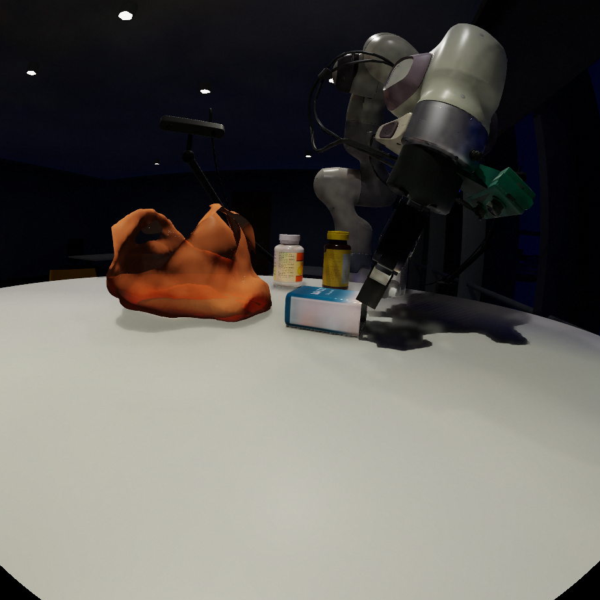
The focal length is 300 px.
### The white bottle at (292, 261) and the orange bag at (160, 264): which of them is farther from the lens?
white bottle

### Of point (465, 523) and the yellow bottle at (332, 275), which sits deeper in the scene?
yellow bottle at (332, 275)

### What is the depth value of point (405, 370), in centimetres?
22.6

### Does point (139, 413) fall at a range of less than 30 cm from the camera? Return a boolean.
True

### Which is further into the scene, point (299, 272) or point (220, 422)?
point (299, 272)

